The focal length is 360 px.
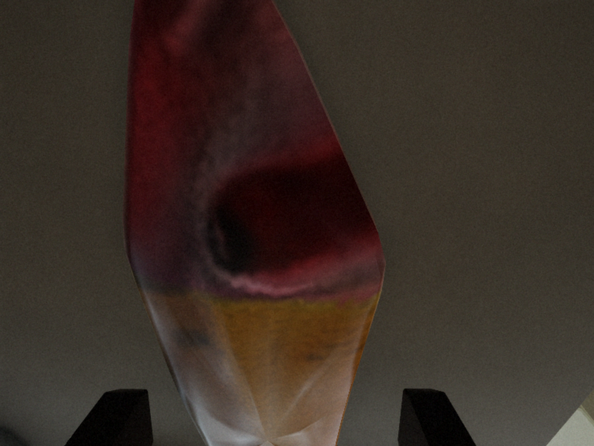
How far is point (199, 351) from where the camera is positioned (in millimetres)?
59

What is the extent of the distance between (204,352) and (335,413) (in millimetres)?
32

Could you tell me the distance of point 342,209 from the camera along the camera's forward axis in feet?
0.143

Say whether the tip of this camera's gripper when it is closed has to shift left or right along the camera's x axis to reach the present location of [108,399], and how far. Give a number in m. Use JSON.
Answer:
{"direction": "left", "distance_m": 0.034}

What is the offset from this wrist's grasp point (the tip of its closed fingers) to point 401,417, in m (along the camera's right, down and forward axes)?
(0.028, 0.000, 0.000)

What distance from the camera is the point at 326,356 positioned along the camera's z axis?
58mm

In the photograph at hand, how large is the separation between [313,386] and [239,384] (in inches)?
0.52

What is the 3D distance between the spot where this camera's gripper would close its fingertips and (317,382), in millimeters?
25

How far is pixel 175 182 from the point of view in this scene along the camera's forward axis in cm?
4.1

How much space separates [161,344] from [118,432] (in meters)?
0.021

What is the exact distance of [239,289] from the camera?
0.049 metres

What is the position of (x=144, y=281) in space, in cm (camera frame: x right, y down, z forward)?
(-2.2, 0.9, 5.3)

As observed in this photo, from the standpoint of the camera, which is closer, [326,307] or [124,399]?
[326,307]

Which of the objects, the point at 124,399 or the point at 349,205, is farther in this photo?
the point at 124,399

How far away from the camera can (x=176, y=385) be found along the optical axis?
68 millimetres

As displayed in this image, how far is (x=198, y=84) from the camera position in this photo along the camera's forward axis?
0.035 m

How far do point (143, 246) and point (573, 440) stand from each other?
1230mm

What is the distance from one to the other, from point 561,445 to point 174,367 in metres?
1.222

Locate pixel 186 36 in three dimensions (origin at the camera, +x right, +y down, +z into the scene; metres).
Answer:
(-0.010, -0.017, 0.033)

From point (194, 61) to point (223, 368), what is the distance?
0.158ft

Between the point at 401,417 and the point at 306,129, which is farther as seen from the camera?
the point at 401,417

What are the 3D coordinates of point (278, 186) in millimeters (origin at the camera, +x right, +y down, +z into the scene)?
(-2, -4, 39)

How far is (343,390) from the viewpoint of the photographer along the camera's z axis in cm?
6.8

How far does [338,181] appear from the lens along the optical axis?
0.042 m
